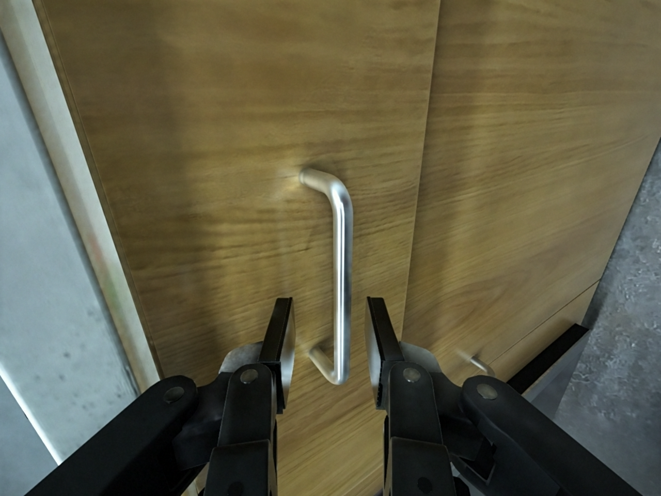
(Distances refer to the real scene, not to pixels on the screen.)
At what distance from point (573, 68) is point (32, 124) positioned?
1.160 ft

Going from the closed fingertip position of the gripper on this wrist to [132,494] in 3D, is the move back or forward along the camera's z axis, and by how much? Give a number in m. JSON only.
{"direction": "back", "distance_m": 0.064}

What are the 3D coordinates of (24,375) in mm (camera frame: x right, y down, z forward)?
(-94, 39, 92)

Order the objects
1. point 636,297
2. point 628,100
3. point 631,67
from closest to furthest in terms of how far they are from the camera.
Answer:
point 631,67 < point 628,100 < point 636,297

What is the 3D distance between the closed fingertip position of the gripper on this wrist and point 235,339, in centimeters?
4.8

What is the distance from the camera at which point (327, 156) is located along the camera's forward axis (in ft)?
0.439

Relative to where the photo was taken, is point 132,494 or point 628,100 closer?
point 132,494

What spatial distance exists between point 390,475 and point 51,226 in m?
0.106

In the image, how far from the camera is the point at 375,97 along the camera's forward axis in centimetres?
13.7

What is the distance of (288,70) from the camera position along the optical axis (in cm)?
11.2

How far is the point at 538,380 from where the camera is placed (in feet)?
1.542

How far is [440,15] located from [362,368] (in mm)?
215

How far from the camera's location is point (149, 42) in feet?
0.288

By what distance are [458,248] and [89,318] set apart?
240mm

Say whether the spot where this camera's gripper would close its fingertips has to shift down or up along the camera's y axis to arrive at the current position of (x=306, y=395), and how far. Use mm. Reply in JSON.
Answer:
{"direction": "down", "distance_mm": 62}

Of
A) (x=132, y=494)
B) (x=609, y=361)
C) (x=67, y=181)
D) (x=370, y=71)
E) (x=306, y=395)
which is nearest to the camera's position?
(x=132, y=494)

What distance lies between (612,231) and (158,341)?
0.679m

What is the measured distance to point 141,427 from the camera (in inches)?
2.74

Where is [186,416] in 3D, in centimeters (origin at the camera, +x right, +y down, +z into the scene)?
(-3.6, 4.2, 7.5)

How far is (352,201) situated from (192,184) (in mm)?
75

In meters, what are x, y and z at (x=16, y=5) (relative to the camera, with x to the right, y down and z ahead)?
(-0.095, -0.073, 0.090)

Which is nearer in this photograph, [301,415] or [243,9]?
[243,9]

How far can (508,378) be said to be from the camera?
0.469 m

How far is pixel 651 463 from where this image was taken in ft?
2.232

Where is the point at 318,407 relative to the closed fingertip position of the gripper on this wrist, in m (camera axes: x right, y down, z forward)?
(-0.008, 0.075, 0.066)

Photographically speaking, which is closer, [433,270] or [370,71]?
[370,71]

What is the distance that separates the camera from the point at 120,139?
92mm
